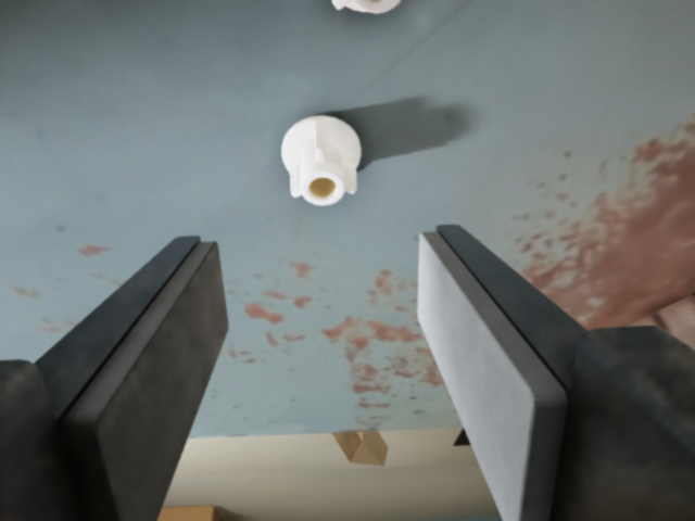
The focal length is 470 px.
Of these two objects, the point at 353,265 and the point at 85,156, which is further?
the point at 353,265

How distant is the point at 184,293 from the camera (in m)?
0.06

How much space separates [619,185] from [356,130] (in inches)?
3.70

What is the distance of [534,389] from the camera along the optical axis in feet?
0.13

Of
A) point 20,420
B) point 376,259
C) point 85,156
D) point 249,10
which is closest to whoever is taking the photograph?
point 20,420

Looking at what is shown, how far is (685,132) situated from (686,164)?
1.4 centimetres

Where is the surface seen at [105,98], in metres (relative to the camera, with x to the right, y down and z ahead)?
(-0.065, -0.044, 0.127)

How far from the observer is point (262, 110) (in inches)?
5.22

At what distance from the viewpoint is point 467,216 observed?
168mm

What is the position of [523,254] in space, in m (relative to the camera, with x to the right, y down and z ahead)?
(0.069, -0.002, 0.185)

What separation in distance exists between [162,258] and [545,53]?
111 millimetres

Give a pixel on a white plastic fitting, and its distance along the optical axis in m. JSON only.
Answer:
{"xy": [317, 170], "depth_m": 0.126}

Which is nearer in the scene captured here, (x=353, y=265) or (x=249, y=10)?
(x=249, y=10)

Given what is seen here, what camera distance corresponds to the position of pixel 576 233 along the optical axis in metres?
0.18

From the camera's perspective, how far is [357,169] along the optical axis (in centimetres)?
15.0

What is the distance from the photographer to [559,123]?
0.14 m

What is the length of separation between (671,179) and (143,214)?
0.589ft

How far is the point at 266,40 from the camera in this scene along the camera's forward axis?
11.9 centimetres
